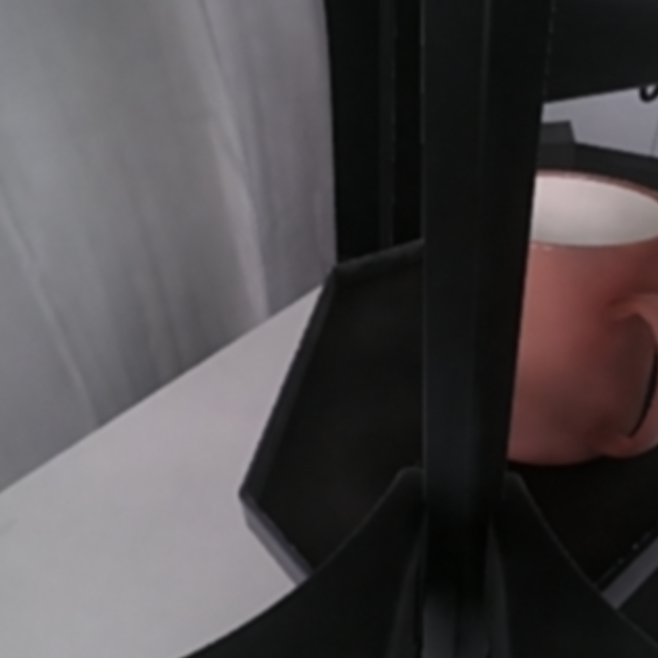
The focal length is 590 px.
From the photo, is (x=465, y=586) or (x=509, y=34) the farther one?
(x=465, y=586)

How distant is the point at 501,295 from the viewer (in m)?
0.074

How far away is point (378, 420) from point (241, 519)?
218mm

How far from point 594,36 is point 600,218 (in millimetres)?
178

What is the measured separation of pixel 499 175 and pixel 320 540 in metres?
0.157

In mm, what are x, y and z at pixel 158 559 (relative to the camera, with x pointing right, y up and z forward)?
(-104, -150, 404)

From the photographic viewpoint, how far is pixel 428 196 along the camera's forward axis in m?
0.073

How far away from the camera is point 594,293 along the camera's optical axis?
169 mm

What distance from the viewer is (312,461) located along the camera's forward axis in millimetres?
229

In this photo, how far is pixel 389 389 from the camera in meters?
0.264

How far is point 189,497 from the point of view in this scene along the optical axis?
0.448 m

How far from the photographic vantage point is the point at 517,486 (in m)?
0.102

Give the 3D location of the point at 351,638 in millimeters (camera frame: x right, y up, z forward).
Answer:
(3, -34, 64)

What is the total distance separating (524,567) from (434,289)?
41 millimetres

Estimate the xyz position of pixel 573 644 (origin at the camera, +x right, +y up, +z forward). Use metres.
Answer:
(0.027, -0.035, 0.059)

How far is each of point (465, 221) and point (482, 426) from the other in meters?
0.032

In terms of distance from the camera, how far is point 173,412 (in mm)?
533

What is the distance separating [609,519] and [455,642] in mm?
104

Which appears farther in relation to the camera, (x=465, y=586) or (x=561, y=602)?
(x=465, y=586)

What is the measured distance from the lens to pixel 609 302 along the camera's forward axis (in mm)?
170
